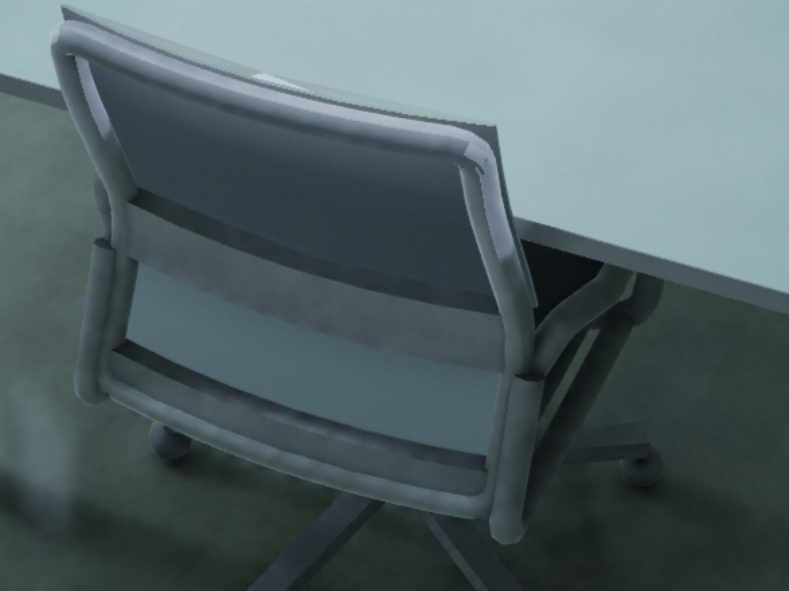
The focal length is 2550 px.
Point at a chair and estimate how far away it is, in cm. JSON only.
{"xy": [411, 298], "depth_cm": 242.6}
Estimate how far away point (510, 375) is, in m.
2.450
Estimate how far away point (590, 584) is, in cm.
296.8
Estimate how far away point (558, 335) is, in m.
2.431
